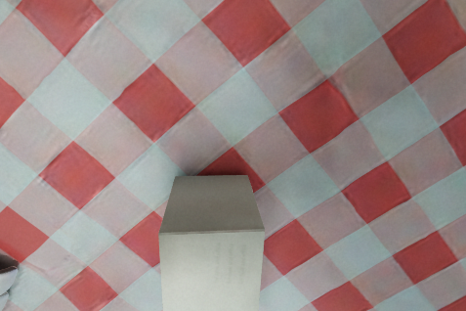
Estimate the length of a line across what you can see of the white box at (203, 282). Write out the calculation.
Physical size ≈ 5.4 cm
Opposite edges: (161, 284), (260, 281)
Size in the image = √((260 − 161)² + (284 − 281)²) = 99 px
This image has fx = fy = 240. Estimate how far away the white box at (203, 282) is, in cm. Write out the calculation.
Depth = focal length × physical size / size in the image = 240 × 5.4 / 99 = 13.1 cm
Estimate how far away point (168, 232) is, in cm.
12.2
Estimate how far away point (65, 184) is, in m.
0.18
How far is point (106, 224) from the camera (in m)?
0.19
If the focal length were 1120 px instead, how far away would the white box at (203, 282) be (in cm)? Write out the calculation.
Depth = focal length × physical size / size in the image = 1120 × 5.4 / 99 = 61.1 cm
